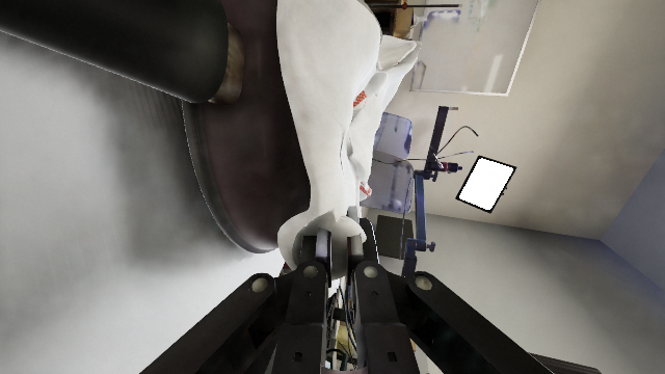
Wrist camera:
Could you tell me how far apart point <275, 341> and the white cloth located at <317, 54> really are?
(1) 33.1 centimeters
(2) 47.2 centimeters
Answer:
1
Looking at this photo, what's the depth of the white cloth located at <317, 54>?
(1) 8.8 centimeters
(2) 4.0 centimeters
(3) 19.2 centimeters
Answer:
1
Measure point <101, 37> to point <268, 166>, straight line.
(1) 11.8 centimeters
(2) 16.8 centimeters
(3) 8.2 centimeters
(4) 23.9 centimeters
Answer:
3
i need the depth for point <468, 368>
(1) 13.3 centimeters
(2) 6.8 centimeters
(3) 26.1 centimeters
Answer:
2
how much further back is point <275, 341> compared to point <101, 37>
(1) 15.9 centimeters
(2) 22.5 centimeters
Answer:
2
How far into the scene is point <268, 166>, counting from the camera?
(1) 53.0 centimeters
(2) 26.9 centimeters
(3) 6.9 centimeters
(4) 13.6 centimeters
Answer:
4
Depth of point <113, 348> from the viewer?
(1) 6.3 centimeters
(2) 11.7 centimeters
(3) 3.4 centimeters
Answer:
2
